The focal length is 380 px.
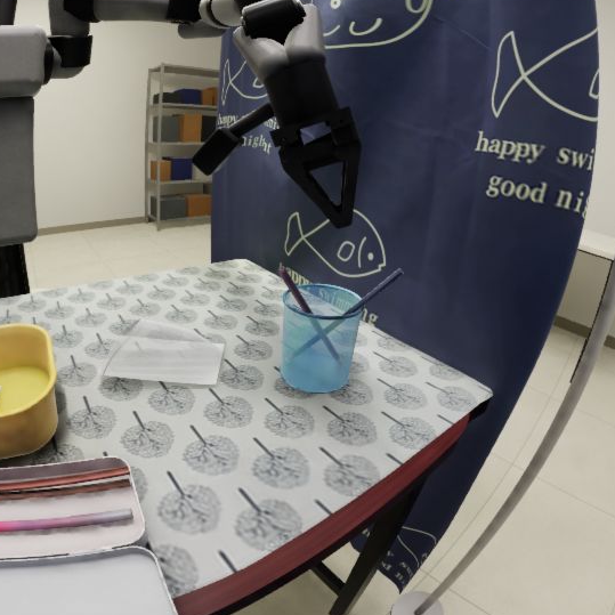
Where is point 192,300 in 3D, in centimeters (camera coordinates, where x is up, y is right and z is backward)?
(0.9, -18.9, -60.2)

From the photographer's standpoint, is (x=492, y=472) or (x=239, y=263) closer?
(x=239, y=263)

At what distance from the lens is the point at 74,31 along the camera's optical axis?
1.488ft

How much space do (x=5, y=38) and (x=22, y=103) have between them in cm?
12.7

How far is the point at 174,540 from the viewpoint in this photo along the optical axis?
0.755 feet

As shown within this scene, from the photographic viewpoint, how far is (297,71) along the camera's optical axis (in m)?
0.255

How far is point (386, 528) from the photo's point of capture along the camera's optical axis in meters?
0.525

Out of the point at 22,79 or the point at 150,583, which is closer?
the point at 150,583

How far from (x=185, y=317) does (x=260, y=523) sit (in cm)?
35.7

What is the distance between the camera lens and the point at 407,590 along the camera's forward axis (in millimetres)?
807

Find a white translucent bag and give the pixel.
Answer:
[124,358]

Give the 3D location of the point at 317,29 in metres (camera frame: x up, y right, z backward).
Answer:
(0.236, 0.014, -0.262)

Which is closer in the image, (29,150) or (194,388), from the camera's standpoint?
(194,388)

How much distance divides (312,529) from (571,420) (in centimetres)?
175.7

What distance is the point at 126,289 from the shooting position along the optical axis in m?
0.611

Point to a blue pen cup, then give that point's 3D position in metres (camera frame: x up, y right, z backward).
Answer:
[308, 346], at (-0.040, 0.001, -0.392)

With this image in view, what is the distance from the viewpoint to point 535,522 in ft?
3.210

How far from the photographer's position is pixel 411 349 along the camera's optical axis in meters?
0.523

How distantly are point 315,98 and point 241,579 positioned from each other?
36.0 centimetres

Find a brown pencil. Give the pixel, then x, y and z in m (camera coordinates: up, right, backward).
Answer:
(47, 493), at (-0.155, -0.197, -0.225)
